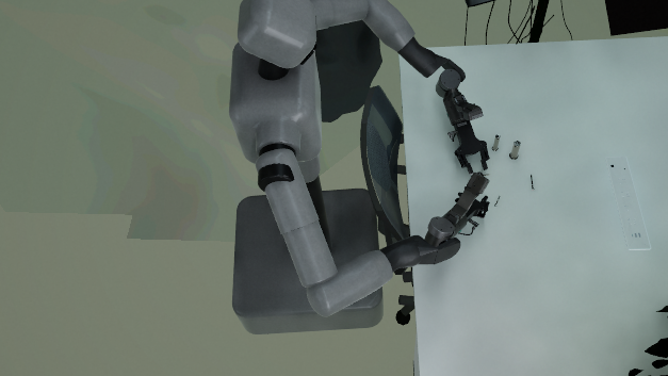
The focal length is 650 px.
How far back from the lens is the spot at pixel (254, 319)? 2.20 m from the camera.
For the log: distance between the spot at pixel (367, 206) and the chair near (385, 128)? I'd say 0.51 m.
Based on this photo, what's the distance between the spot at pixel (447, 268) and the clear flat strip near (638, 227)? Looks like 0.52 m.
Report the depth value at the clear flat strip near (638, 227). That's 1.72 m.
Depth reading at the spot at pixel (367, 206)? Roughly 2.36 m from the viewpoint.
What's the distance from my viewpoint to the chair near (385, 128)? 1.91 m or so.
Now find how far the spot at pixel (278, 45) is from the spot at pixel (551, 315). Approximately 0.95 m.
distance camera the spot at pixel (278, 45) Depth: 1.32 m.
